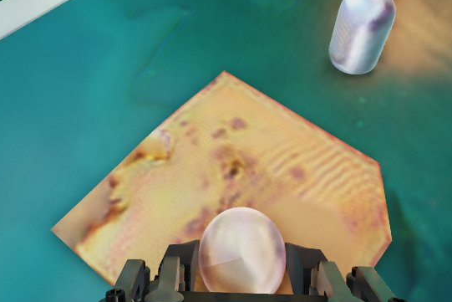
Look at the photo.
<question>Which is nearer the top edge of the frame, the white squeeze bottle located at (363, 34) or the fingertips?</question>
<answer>the white squeeze bottle located at (363, 34)</answer>
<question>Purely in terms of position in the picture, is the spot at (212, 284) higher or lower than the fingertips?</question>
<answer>lower</answer>
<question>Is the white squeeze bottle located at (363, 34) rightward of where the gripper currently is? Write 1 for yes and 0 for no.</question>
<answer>1</answer>
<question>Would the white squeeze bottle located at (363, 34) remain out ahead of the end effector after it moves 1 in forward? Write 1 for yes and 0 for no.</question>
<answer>1</answer>
